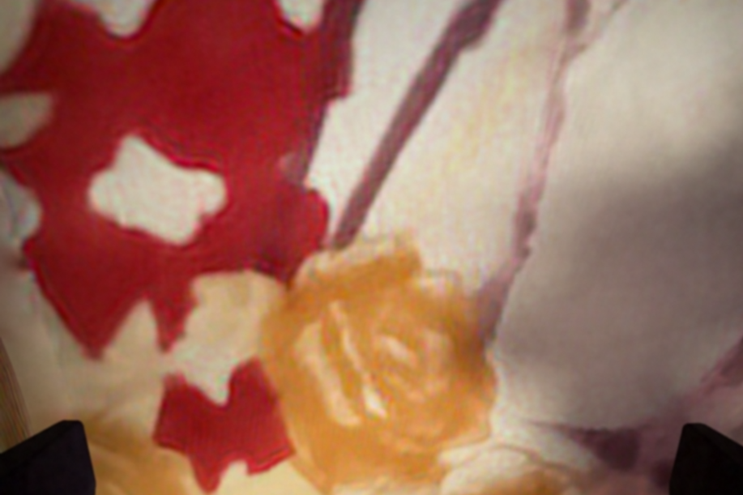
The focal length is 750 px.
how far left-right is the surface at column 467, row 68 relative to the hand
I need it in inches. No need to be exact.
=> Roughly 1in right for the surface at column 467, row 68.
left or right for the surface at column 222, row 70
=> For the surface at column 222, row 70, it's left.
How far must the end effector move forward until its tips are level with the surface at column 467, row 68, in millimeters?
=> 170mm or so.
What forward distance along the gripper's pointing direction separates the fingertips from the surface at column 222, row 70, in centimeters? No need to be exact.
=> Roughly 17cm ahead of the tips.
